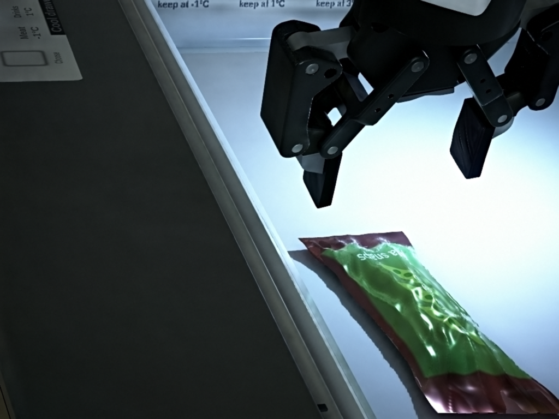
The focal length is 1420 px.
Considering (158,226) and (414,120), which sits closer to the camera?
(158,226)

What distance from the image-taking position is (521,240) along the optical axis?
849mm

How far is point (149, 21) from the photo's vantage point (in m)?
0.745

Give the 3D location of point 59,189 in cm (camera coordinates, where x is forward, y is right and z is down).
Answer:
(53.1, -8.3, -0.8)

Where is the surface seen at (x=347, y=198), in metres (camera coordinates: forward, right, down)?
(0.871, 0.042, -0.007)

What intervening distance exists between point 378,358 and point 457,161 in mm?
109

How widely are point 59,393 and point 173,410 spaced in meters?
0.035

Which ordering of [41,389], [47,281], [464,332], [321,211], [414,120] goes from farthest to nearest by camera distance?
[414,120] → [321,211] → [464,332] → [47,281] → [41,389]

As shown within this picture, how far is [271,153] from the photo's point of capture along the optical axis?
91.2 centimetres

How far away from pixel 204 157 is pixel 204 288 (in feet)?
0.388

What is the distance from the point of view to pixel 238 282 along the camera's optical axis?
1.602ft

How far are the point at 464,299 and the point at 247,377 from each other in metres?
0.361

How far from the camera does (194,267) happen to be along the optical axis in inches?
19.45

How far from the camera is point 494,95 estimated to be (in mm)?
651

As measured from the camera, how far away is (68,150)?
0.558m

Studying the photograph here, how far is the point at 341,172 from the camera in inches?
35.41

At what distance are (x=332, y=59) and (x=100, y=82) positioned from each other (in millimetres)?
101

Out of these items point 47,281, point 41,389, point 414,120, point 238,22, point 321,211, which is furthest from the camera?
point 238,22

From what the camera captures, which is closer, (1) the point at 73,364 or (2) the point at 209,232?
(1) the point at 73,364

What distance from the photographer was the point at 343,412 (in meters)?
0.473

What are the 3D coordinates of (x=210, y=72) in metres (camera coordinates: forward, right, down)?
(1.010, -0.049, -0.097)

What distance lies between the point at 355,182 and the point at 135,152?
34.4cm

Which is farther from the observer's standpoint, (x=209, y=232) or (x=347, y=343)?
(x=347, y=343)
